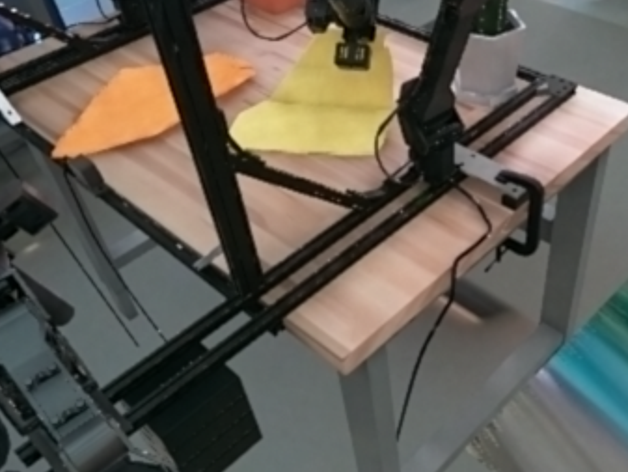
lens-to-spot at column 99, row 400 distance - 85 cm.
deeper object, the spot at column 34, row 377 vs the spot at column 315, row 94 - The spot at column 315, row 94.
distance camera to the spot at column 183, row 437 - 85 cm.
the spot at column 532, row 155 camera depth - 113 cm.
